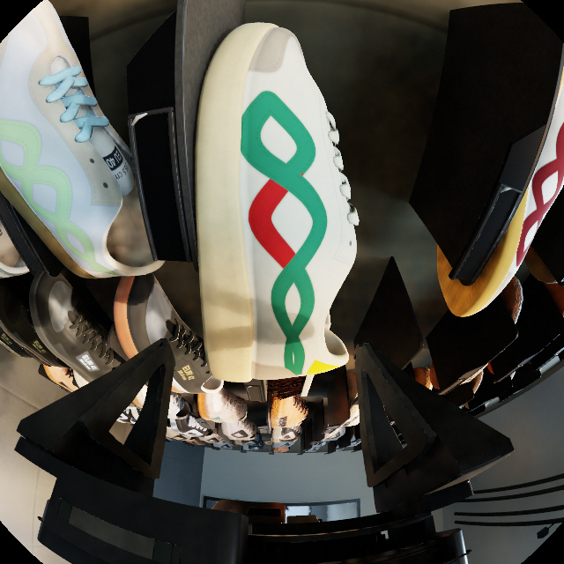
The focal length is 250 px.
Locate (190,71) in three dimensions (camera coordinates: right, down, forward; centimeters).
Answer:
(-3.8, -8.7, 7.5)

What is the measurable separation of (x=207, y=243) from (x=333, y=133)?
9.2cm

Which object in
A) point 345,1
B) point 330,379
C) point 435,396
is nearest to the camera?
point 435,396

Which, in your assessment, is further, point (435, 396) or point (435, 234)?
point (435, 234)

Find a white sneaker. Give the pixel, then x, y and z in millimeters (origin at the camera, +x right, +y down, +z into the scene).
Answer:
(293, 179), at (5, -46, 108)

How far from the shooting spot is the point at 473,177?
139mm

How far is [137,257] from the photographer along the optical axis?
0.703ft

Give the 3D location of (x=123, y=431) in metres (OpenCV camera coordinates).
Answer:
(-0.904, 0.853, 1.083)

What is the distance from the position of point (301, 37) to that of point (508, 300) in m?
0.39

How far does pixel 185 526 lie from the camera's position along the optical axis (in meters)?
0.03

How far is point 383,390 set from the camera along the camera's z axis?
3.10 inches

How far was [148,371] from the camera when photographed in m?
0.09

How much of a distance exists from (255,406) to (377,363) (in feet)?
2.86

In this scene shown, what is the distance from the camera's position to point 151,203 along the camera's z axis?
0.11 meters

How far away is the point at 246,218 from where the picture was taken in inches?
4.35

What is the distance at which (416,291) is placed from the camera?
35.8cm

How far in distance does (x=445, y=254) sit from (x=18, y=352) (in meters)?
0.81

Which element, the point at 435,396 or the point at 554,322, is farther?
the point at 554,322
